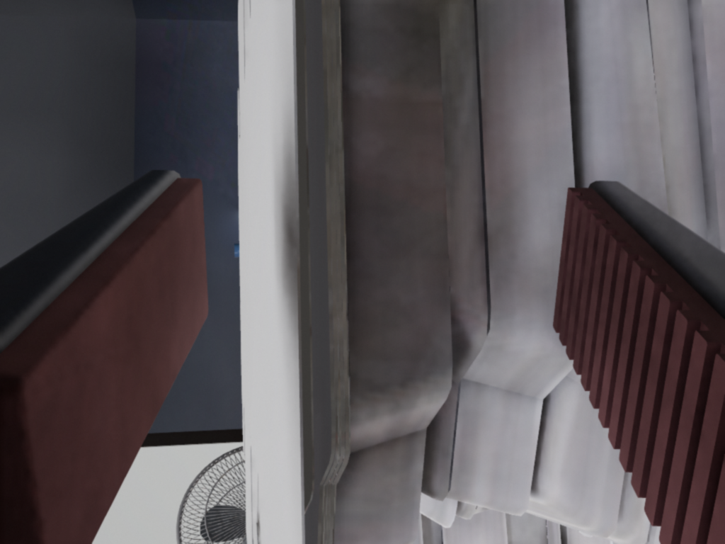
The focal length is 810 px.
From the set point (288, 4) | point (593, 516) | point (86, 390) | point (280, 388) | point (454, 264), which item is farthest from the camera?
point (593, 516)

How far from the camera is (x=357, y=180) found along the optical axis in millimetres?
138

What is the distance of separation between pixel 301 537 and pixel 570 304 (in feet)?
0.143

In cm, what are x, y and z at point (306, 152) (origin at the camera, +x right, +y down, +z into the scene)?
(-0.9, -1.9, 13.1)

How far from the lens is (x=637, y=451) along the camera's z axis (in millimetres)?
74

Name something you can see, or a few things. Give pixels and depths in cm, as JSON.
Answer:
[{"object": "grey pedestal fan", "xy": [212, 526], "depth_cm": 193.8}]

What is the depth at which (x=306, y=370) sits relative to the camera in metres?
0.136

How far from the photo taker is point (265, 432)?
0.554 ft

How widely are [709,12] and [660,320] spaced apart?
0.342 ft

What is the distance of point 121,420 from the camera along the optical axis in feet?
0.240

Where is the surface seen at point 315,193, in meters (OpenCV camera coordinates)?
(-0.009, -0.015, 0.151)

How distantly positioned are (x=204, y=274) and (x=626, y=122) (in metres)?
0.085

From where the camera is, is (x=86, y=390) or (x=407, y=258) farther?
(x=407, y=258)

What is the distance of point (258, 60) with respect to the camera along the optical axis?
176 millimetres

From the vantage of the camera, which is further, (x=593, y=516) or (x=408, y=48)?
(x=593, y=516)

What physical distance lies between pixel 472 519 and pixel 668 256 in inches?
11.21

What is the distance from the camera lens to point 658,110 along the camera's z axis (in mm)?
148

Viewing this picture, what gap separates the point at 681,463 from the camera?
0.209ft
